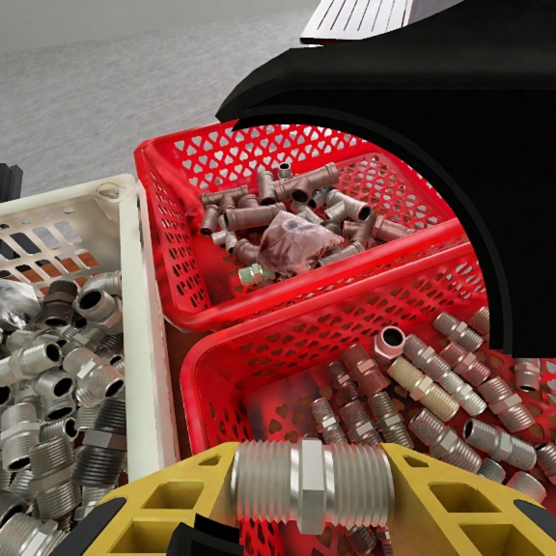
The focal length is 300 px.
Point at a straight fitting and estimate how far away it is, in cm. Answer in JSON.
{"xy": [318, 486], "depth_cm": 7.4}
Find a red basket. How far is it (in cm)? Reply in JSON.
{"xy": [210, 357], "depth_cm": 19.5}
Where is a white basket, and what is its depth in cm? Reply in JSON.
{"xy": [112, 236], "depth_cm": 26.3}
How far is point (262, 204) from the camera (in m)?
0.377
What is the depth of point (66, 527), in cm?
20.2
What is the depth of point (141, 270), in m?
0.188
